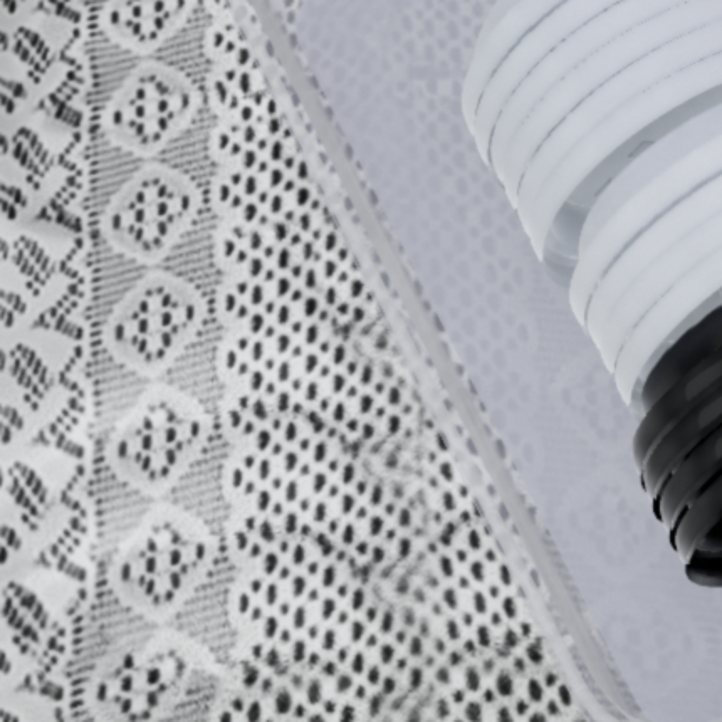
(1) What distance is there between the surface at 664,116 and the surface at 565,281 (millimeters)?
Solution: 45 millimeters
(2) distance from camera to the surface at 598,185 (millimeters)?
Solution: 478 millimeters
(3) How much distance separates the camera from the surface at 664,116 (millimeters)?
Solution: 463 millimeters
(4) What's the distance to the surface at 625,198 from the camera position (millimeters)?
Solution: 436 millimeters
